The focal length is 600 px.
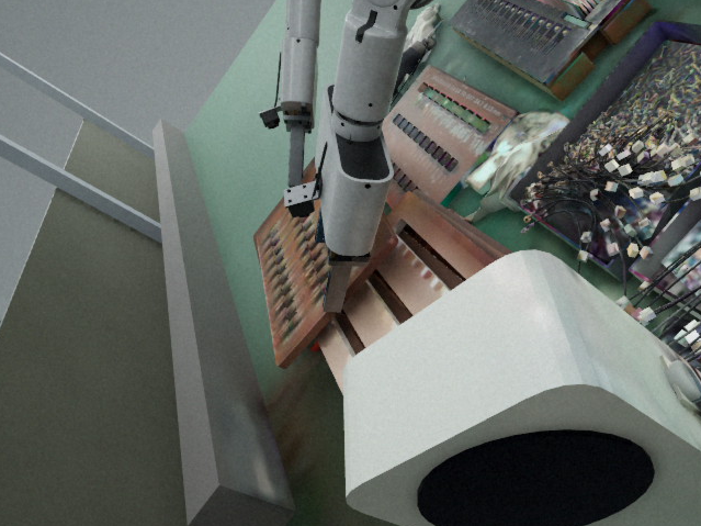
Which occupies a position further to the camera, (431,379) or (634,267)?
(634,267)

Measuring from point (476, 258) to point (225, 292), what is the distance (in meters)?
0.709

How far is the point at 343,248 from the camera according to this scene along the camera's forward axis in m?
0.542

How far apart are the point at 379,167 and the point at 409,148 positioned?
393 millimetres

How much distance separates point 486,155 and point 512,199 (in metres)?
0.135

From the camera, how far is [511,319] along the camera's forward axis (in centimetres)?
26.2

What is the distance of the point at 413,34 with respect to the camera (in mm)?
1069

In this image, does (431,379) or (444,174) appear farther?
(444,174)

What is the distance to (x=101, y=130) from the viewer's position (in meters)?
2.264

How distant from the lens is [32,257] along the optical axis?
112.7cm

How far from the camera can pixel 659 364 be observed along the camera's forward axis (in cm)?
30.8

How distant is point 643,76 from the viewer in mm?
595

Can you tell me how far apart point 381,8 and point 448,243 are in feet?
0.768

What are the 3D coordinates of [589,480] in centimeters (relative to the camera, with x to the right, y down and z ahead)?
(11.4, 10.3, 28.5)

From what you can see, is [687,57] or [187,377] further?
[187,377]

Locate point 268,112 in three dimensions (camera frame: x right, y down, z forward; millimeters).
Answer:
(-120, -220, 874)

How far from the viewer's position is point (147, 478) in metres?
0.824
